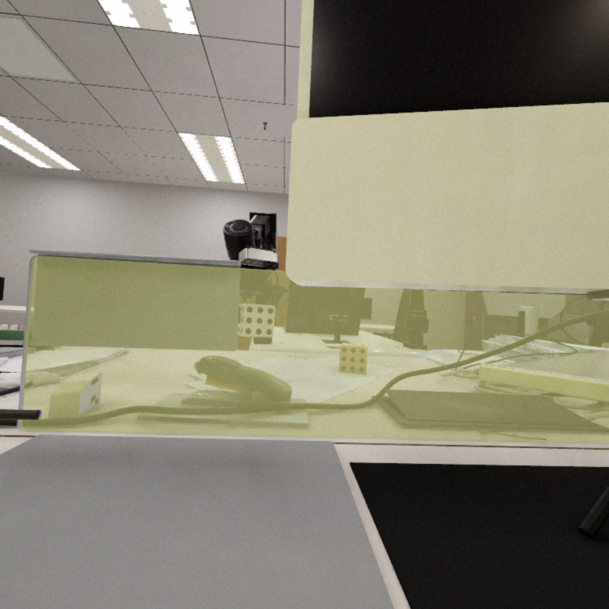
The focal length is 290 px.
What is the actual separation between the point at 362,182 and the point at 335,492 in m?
0.186

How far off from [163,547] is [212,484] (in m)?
0.052

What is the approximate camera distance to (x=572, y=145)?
0.371ft

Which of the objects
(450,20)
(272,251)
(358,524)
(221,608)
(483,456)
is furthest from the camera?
(272,251)

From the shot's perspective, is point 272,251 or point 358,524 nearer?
point 358,524

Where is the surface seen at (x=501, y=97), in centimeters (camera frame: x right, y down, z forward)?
(8.7, -9.1, 12.7)

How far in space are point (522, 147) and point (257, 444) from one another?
26.0 cm

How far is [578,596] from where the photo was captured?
0.132 meters

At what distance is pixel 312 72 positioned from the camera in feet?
0.458

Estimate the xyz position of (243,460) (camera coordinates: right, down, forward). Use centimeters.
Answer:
(-4.7, 12.0, 22.1)

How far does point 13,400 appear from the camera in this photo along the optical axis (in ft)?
1.138

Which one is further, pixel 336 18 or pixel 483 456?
pixel 483 456

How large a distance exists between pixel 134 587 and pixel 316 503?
0.097 meters

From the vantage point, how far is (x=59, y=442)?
23.4 cm

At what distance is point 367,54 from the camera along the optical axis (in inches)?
5.36

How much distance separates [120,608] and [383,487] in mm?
162

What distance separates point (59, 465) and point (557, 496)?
35.5cm

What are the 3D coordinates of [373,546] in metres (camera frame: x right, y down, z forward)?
(0.037, 0.132, 0.157)

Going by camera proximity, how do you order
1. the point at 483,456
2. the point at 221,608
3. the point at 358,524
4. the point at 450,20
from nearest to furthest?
the point at 221,608 < the point at 450,20 < the point at 358,524 < the point at 483,456

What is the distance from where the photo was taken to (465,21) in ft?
0.429

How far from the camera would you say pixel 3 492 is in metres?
0.171

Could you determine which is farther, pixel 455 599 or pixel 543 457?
pixel 543 457

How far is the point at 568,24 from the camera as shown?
0.125 metres
